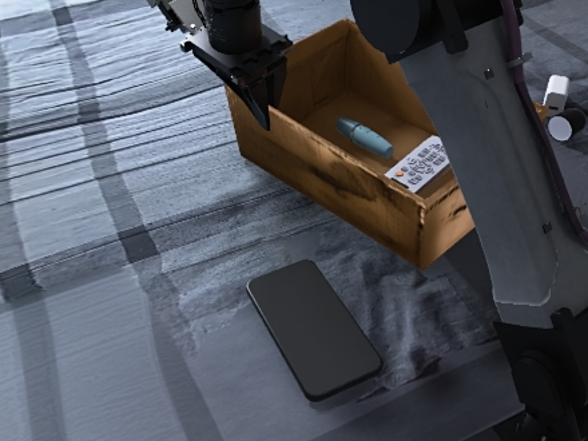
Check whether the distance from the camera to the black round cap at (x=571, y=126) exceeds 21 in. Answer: yes
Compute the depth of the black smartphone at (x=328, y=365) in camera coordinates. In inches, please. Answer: 22.8 in
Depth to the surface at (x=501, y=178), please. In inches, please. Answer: 15.6 in
